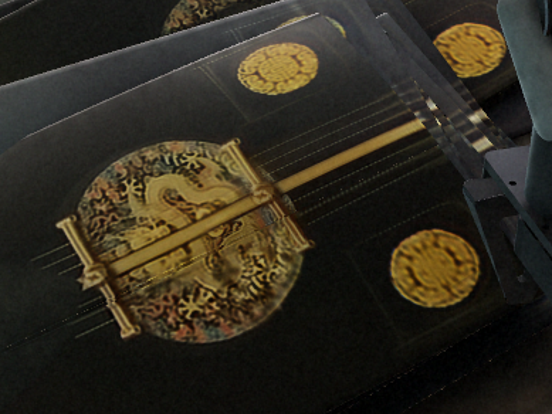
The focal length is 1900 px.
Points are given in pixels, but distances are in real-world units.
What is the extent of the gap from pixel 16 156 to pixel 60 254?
0.096m

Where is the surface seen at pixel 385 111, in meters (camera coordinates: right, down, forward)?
(0.069, -0.061, 1.207)

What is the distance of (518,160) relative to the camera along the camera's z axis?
0.985 m

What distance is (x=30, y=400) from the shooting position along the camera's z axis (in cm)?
109.3

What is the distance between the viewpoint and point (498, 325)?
3.816 feet

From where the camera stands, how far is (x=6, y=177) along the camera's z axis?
120.7 centimetres

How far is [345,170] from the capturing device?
117.8cm

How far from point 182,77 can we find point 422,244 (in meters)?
0.214

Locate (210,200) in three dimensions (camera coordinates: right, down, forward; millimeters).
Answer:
(-40, -4, 1172)

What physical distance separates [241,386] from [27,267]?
0.505ft

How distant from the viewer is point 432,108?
1.257 metres

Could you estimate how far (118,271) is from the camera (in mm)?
1144

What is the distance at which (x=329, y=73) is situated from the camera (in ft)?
4.057

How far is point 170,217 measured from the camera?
3.826ft

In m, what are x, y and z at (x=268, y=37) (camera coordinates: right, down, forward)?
(-0.005, -0.114, 1.275)

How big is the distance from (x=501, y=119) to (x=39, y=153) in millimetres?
318

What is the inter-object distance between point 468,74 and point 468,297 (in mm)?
243
